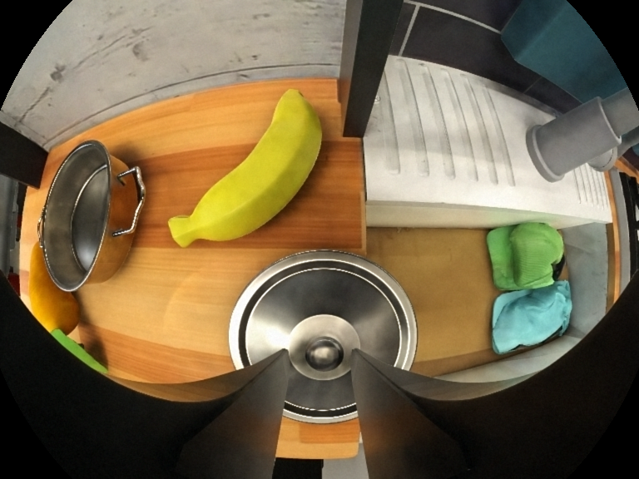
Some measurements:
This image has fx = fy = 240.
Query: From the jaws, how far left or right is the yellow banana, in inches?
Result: In the left-right direction, the yellow banana is displaced from the claw by 1.0 in left.
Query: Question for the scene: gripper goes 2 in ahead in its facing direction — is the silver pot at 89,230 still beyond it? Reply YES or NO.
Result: NO.
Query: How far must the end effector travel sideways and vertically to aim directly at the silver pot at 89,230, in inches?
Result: To aim the arm at the silver pot at 89,230, jog it 6.8 in left and 2.0 in up.
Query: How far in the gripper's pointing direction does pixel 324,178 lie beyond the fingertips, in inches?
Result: Pixel 324,178 lies ahead of the gripper tips, along the gripper axis, by 2.1 in.
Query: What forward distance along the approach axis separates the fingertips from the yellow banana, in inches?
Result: In the pointing direction, the distance still to close between the jaws and the yellow banana is 0.8 in.
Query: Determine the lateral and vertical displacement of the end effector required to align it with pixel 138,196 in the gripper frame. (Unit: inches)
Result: The alignment correction needed for pixel 138,196 in the gripper's frame is 4.7 in left and 2.7 in up.
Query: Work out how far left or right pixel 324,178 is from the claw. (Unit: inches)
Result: The sideways correction needed to align the end effector with pixel 324,178 is 0.1 in right.
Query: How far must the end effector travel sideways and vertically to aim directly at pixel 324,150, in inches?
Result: To point right at pixel 324,150, I need to shift 0.1 in right and 3.4 in up.
